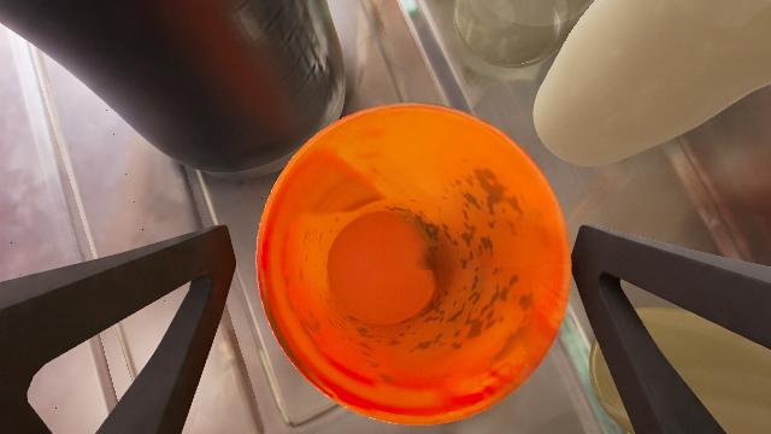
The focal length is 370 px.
- Measure the width of the orange cup at x=384, y=297 from the image.
- 0.082 m.
- please estimate depth for the orange cup at x=384, y=297
- 0.203 m.
